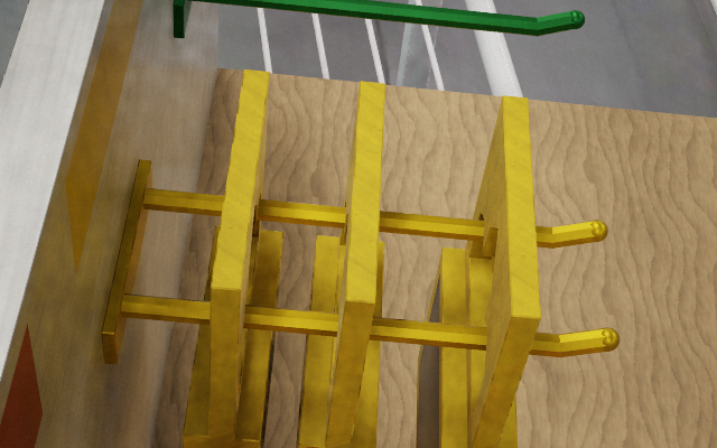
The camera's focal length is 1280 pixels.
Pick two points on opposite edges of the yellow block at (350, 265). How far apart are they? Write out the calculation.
Real size: about 1.8 cm
Edge pixels: (313, 263), (384, 267)
Apparent size = sqrt((384 - 313)^2 + (267 - 263)^2) = 71 px
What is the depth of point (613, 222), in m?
0.486
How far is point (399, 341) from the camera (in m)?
0.286
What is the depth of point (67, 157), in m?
0.220
